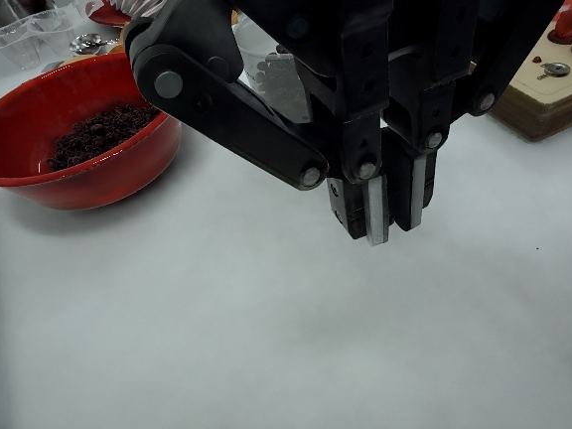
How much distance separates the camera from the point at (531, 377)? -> The estimated depth of the point at (531, 377) from the camera is 183 mm.
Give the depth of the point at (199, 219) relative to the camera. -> In camera coordinates, the point at (199, 219) has a depth of 289 mm.
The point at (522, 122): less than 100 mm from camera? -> nope
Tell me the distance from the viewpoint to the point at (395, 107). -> The camera sees the point at (395, 107) at a depth of 140 mm.
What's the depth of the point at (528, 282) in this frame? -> The distance between the lens and the point at (528, 282) is 213 mm.
